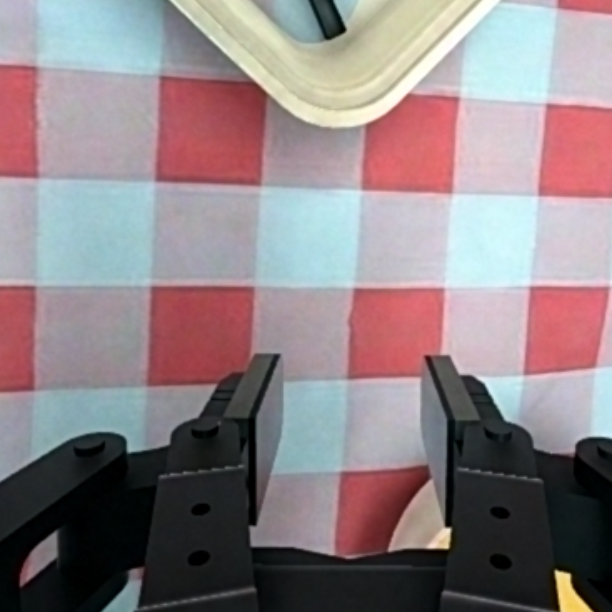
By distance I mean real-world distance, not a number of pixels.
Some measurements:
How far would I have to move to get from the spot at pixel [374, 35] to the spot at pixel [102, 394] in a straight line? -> About 17.1 cm.
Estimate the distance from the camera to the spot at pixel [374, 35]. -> About 19.3 cm.
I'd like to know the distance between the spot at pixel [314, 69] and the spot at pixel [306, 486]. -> About 17.4 cm.
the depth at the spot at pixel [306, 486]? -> About 27.0 cm.
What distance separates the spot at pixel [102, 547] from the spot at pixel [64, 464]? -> About 1.5 cm.
